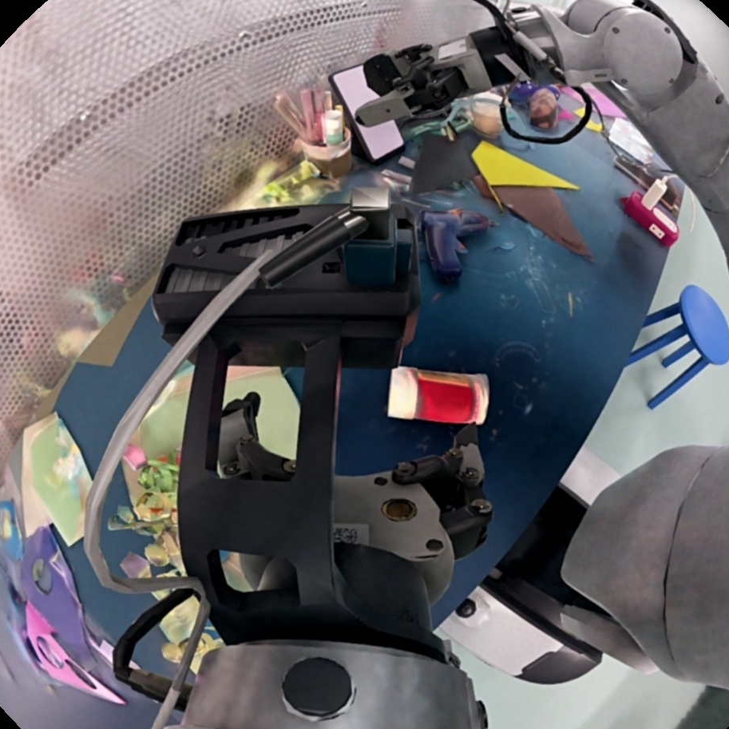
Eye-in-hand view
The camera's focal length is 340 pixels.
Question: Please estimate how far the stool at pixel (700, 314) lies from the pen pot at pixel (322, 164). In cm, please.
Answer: Approx. 124.1 cm

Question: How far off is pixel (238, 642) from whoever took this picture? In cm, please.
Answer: Approx. 6.5 cm

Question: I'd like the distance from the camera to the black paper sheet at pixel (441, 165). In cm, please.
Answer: Approx. 48.8 cm

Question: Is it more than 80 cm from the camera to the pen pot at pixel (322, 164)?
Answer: Nope

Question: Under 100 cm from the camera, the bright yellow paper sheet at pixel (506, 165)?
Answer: Yep

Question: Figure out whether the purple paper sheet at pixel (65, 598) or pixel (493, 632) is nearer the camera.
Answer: The purple paper sheet at pixel (65, 598)

